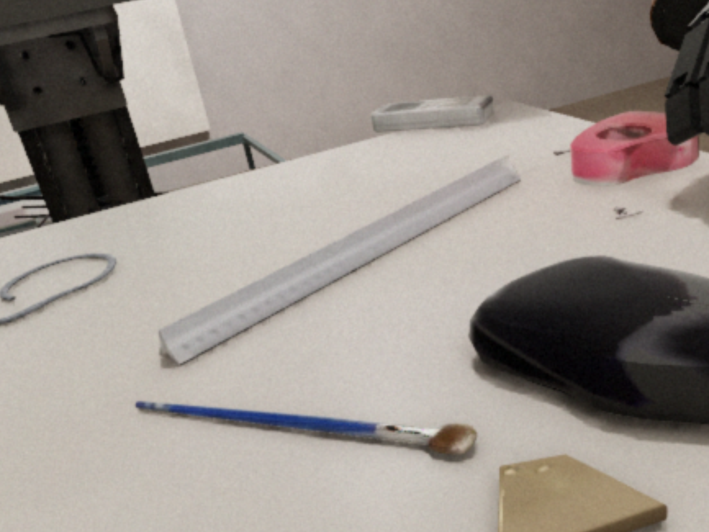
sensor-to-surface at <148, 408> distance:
40.4 centimetres
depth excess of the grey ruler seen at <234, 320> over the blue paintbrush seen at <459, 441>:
15.2 centimetres
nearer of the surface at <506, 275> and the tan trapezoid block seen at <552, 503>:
The tan trapezoid block seen at <552, 503>
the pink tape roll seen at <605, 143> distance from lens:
58.9 centimetres
